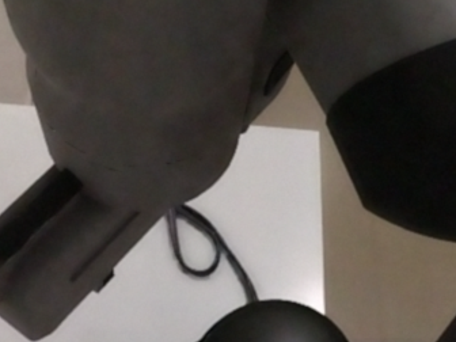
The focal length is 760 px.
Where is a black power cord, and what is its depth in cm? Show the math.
Pixel: (175, 243)
Endpoints: (188, 272), (227, 245)
Span in the image = √((227 − 188)² + (272 − 245)²) = 47 px
Real span ≈ 5.2 cm
Depth = focal length × real span ÷ span in the image = 760 × 5.2 ÷ 47 = 84.1 cm
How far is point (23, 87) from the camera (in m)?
1.126
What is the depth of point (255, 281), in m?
0.788
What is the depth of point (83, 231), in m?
0.325
